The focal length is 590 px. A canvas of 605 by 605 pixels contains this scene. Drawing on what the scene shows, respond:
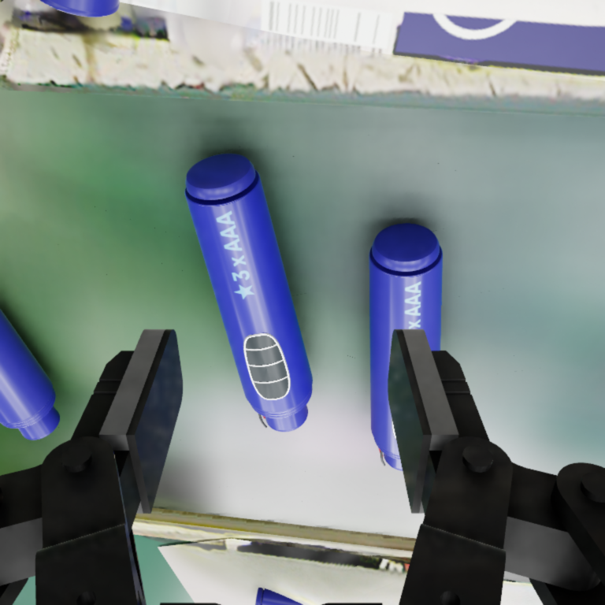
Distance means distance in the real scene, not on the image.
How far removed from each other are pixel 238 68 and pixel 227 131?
0.118 ft

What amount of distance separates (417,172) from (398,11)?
7.3 centimetres

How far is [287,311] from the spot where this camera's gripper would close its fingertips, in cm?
14.6

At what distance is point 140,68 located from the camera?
22.0cm

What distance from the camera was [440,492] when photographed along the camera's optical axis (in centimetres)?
9.6

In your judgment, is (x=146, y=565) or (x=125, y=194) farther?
(x=146, y=565)

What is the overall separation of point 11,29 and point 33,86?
22 millimetres

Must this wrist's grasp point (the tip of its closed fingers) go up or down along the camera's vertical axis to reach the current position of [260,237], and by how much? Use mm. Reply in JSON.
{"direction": "up", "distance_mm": 44}

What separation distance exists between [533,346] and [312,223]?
5.59 inches

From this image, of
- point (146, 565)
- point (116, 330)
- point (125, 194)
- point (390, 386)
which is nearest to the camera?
point (390, 386)

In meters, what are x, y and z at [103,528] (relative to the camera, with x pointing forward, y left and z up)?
(0.090, 0.030, -0.035)

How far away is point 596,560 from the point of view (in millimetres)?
88

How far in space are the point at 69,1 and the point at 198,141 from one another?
88mm

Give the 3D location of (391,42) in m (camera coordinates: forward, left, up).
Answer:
(0.200, -0.030, 0.088)

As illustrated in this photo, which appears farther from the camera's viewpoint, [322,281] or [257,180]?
[322,281]

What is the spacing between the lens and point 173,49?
0.213 m

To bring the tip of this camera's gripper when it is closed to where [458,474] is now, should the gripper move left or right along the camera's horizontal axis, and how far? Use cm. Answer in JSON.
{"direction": "right", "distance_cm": 3.1}

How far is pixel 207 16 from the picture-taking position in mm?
201

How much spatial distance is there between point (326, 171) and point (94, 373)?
0.743ft

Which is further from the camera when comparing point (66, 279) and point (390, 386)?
point (66, 279)

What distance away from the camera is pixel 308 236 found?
11.18 inches

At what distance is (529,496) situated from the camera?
3.99 inches

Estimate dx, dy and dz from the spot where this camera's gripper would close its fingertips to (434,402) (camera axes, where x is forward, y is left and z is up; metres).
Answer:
(-0.027, -0.030, -0.004)

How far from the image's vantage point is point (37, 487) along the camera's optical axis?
0.338ft

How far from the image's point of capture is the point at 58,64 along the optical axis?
0.223 meters

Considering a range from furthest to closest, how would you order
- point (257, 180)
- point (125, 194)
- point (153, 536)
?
point (153, 536), point (125, 194), point (257, 180)

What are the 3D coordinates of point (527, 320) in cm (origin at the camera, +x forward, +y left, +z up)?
(30.6, -11.7, -0.9)
